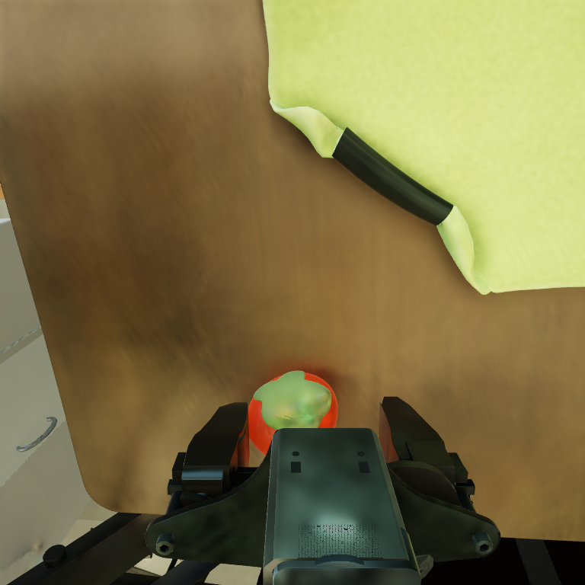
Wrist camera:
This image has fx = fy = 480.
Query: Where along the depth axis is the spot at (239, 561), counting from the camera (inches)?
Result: 5.5 in
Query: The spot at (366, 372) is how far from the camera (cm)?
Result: 21.7 cm
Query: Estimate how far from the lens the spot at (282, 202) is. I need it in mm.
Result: 195 mm
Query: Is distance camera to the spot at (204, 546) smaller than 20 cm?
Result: Yep
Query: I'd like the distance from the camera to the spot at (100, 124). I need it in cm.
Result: 19.4 cm
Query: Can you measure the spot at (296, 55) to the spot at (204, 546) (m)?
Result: 0.164 m
